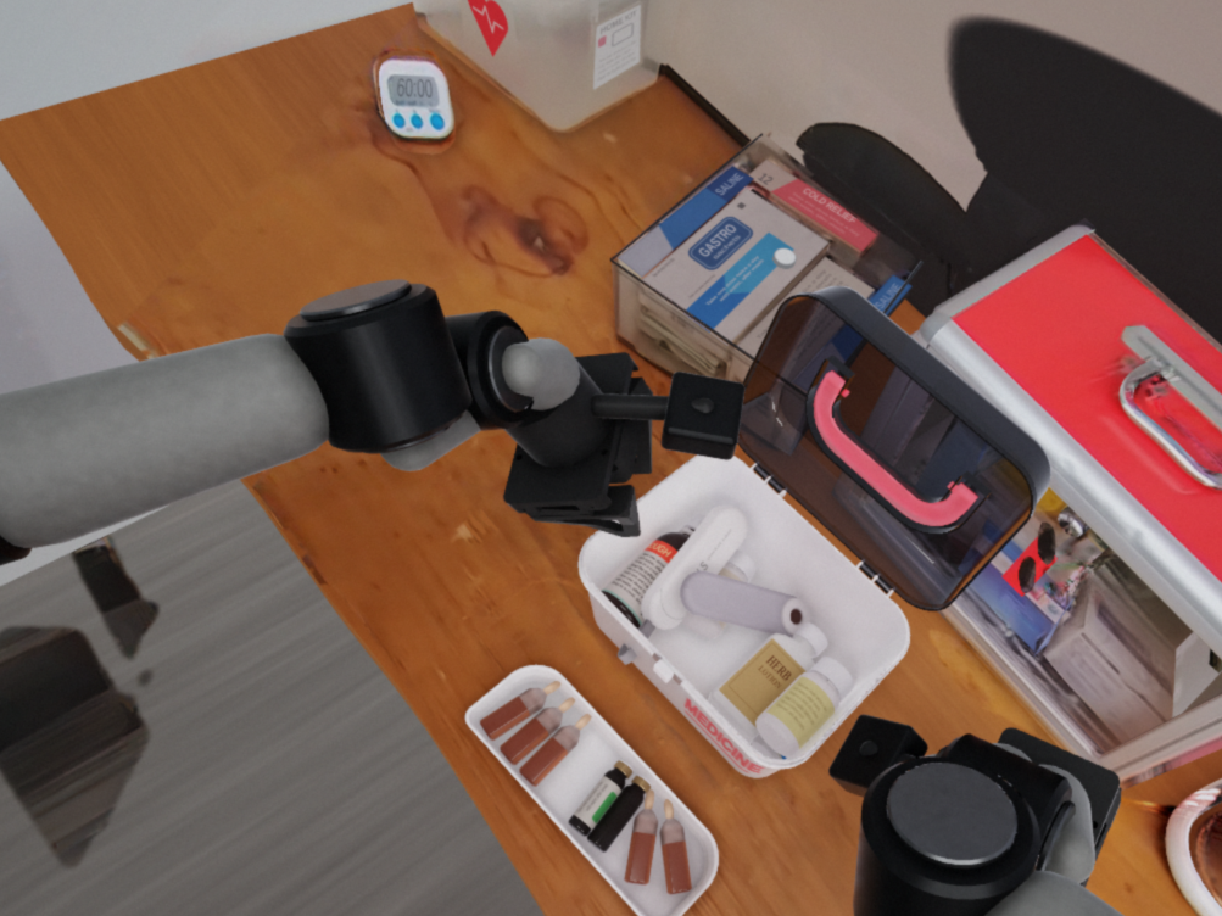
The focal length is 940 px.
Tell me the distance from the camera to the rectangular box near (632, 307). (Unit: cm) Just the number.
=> 84.4
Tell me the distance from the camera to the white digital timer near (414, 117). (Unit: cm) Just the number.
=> 97.5
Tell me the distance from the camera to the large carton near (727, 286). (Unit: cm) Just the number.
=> 82.0
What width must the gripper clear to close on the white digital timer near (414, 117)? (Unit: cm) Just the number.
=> 7.0
